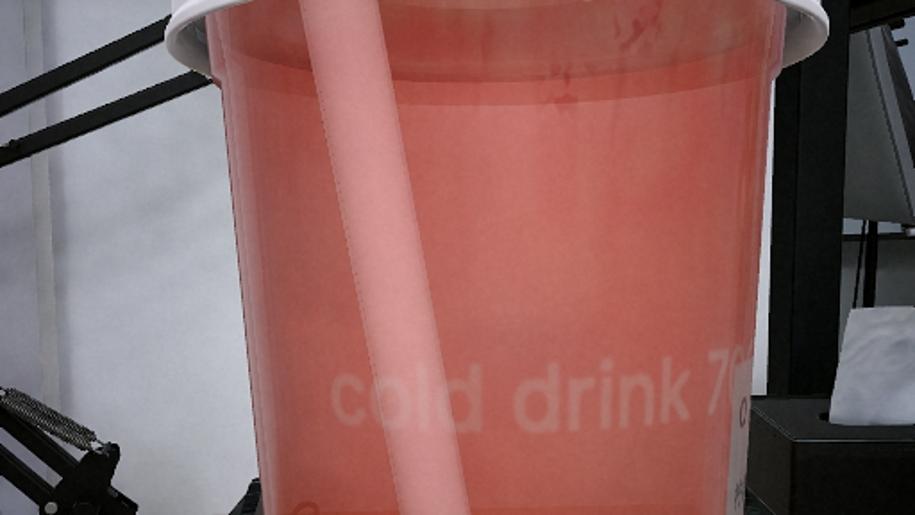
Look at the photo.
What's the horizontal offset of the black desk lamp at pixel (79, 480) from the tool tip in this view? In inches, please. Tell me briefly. Around 8.5 inches to the left.
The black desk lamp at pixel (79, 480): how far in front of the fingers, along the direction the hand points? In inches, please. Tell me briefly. The black desk lamp at pixel (79, 480): 11.7 inches.
